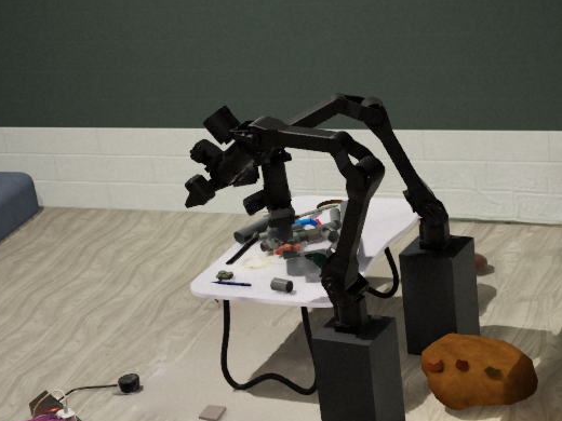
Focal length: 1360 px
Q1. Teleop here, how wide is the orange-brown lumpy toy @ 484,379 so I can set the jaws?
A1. ~25 centimetres

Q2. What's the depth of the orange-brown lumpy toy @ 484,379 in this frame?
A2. ~310 centimetres

